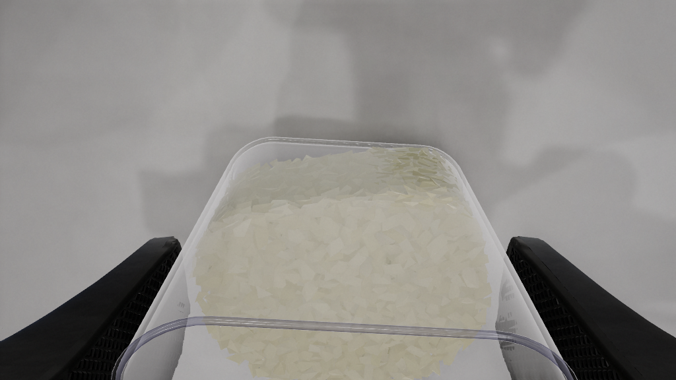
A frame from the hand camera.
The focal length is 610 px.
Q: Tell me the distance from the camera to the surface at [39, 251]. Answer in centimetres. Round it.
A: 22
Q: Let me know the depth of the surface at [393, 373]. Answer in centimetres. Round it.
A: 14
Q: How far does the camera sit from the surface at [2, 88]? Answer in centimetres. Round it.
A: 20
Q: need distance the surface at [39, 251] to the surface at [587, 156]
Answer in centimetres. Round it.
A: 19
